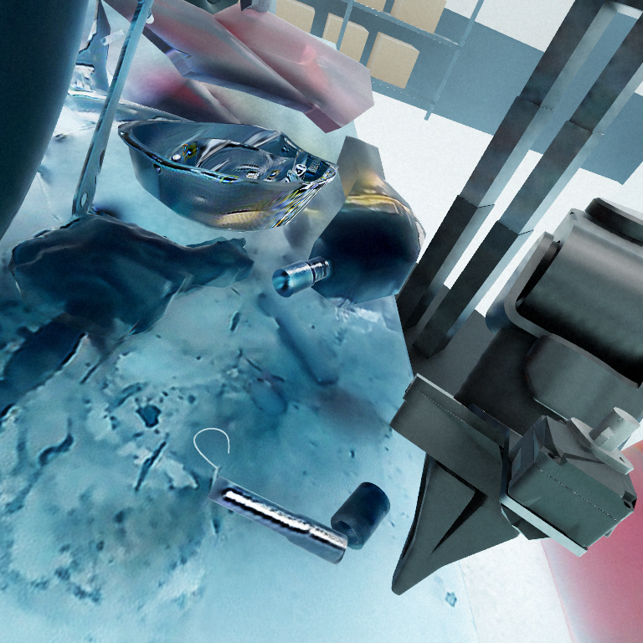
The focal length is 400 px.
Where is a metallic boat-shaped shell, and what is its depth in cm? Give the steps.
Pixel: (223, 196)
Edges: (133, 168), (324, 185)
Size in pixels = sqrt((324 - 133)^2 + (185 - 168)^2) = 192 px
Physical size: about 20.0 cm
Distance from the camera = focal length * physical size / size in pixels = 400 * 20.0 / 192 = 41.7 cm
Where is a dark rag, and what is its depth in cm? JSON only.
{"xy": [95, 275], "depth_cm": 30.5}
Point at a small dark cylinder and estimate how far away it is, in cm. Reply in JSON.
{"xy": [357, 506], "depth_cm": 23.8}
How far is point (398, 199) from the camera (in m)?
0.465
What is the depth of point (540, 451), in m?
0.112
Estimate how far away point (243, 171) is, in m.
0.503
